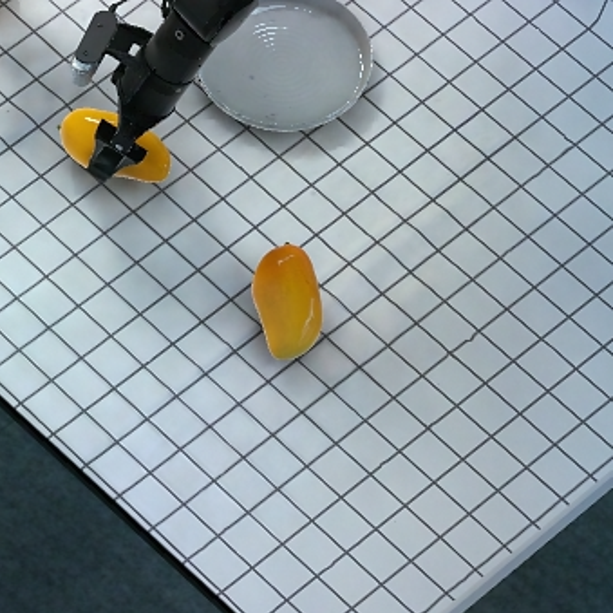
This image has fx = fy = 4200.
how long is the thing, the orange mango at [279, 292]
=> Roughly 0.11 m.
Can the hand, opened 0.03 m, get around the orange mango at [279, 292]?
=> No.
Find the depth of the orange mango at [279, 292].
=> Roughly 4.11 m from the viewpoint.
